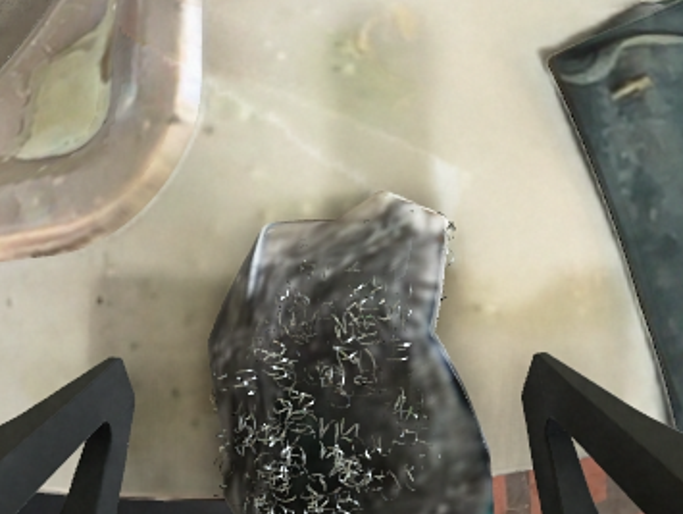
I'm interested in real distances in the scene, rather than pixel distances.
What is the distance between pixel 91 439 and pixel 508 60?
0.146 meters

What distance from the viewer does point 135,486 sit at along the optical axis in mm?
119

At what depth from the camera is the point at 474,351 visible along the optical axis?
0.125 m

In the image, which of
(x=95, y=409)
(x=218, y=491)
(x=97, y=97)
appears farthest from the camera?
(x=97, y=97)

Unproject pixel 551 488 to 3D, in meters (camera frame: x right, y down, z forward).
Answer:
(0.044, 0.048, 0.093)

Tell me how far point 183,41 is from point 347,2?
0.163ft

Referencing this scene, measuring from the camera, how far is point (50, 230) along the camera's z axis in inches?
5.02

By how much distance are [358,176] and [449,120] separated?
0.030 meters

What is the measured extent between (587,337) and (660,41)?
0.094 m

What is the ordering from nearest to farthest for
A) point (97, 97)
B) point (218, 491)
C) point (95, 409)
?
1. point (95, 409)
2. point (218, 491)
3. point (97, 97)

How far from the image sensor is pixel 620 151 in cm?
13.0

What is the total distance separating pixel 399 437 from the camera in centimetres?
10.2

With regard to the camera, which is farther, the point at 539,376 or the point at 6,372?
the point at 6,372

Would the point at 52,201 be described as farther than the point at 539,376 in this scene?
Yes

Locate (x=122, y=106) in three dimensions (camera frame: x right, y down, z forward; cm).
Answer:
(-6.2, -4.3, 13.3)

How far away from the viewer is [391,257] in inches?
4.51

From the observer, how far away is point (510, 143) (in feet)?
0.436

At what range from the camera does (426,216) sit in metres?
0.120

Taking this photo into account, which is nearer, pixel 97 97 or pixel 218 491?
pixel 218 491

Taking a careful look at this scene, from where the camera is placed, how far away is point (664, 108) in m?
0.127

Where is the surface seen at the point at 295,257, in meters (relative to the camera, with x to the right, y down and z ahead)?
(-0.011, 0.000, 0.120)

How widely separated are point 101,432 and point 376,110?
10.5cm
